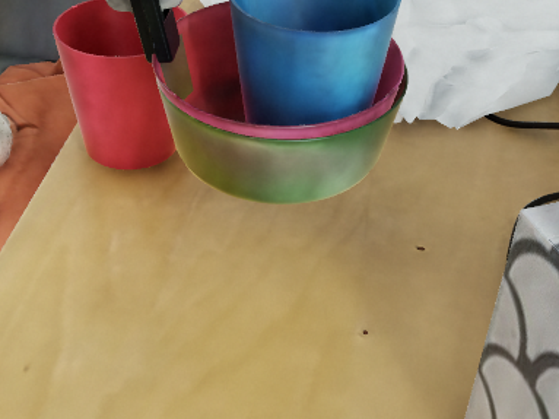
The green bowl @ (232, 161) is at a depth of 41.1 cm.
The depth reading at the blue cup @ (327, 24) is 45.9 cm.
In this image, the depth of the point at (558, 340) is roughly 30.1 cm.
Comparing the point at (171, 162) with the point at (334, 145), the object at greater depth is the point at (171, 162).
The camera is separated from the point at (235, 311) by 45.3 cm.
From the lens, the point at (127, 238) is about 49.5 cm away.
